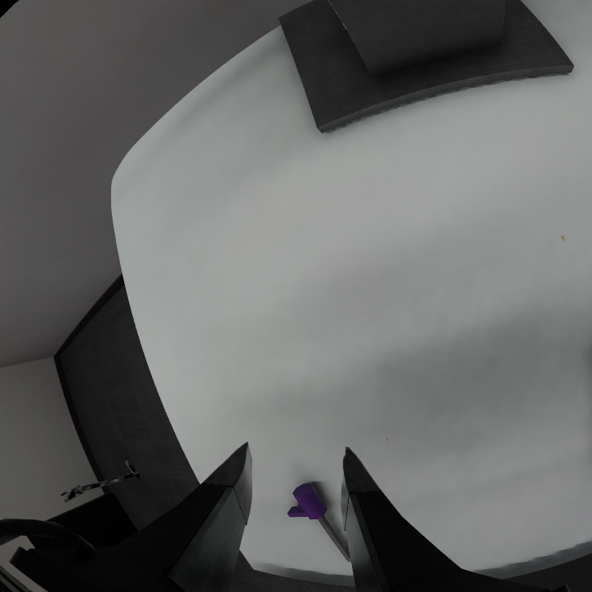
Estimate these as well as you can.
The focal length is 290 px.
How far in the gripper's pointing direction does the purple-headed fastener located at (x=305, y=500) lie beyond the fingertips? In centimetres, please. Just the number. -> 5.5
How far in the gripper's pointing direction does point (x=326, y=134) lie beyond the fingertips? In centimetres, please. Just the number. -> 11.8
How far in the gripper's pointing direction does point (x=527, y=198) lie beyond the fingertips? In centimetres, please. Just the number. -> 6.0
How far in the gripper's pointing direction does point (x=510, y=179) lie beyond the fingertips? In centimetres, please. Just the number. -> 6.6
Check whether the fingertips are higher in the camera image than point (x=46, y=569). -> Yes.
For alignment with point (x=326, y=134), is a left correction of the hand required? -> No.
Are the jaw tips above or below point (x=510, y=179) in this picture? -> Below.
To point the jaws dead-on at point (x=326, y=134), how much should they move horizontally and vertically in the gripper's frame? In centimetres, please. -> right 1.3, then up 14.0
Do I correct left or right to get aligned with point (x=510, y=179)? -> right
